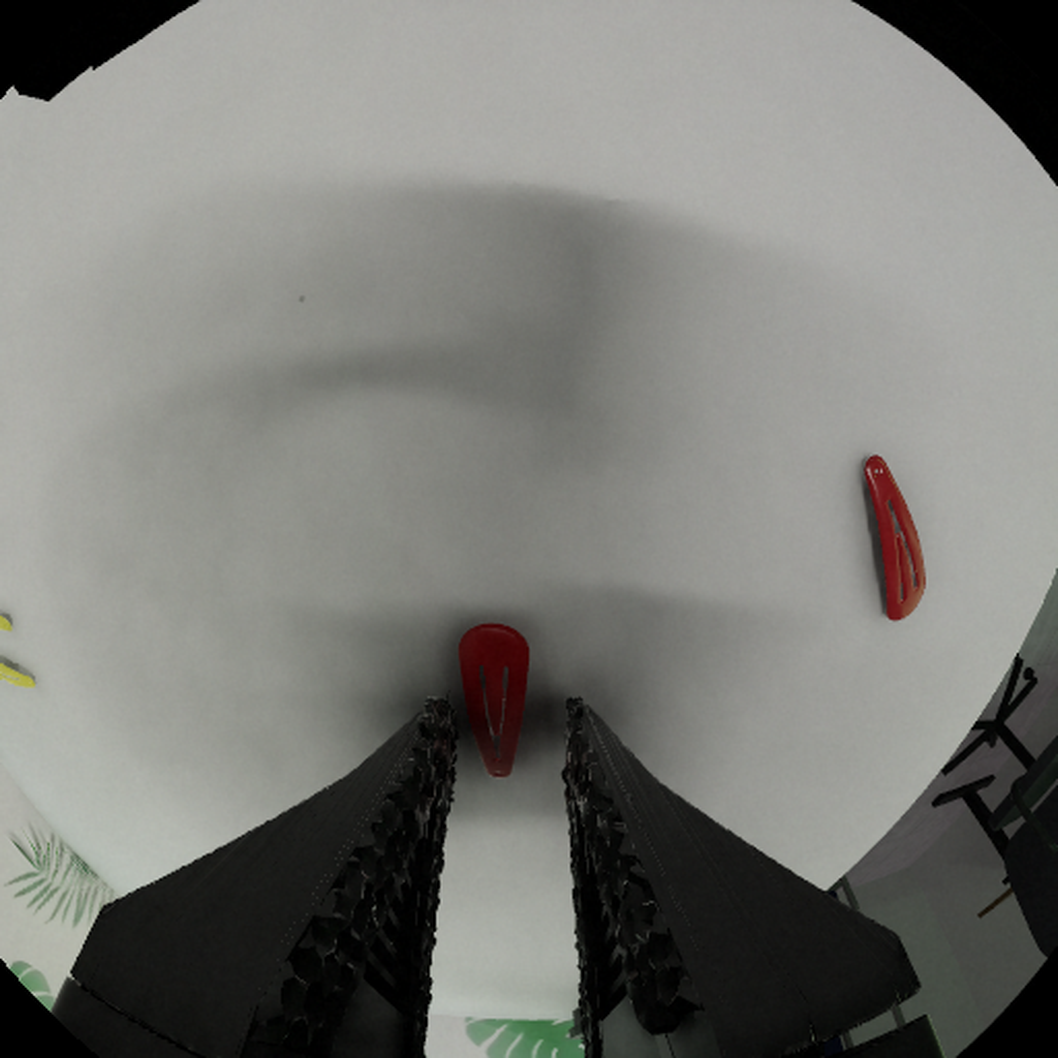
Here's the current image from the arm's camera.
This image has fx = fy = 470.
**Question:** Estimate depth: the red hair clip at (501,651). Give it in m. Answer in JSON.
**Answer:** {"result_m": 0.083}

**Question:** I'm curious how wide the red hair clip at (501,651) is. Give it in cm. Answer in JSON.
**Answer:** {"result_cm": 1.1}

